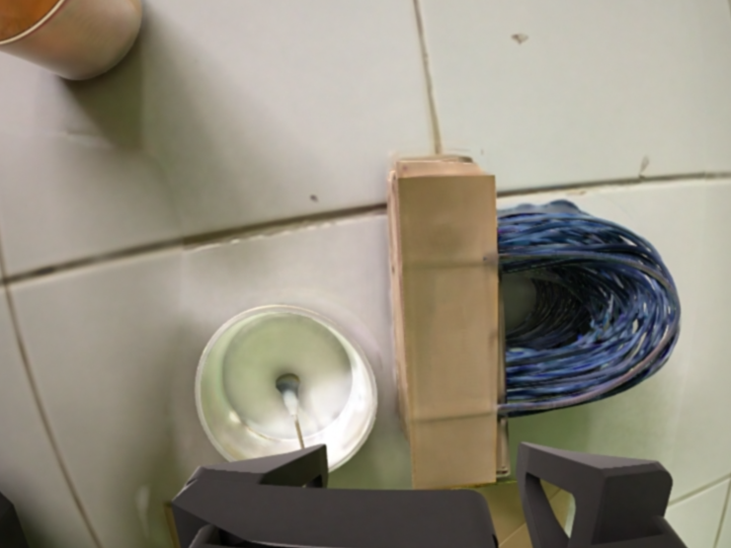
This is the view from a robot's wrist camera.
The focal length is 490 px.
What forward distance along the approach axis separates the fingertips from the brown cardboard strip @ column 449, row 274?
59 millimeters.
how much distance between gripper fingers and the glue swab
138 millimeters.
Which is closer to the gripper's jaws: the spot at column 642, row 354, or the spot at column 505, row 500?
The spot at column 642, row 354.
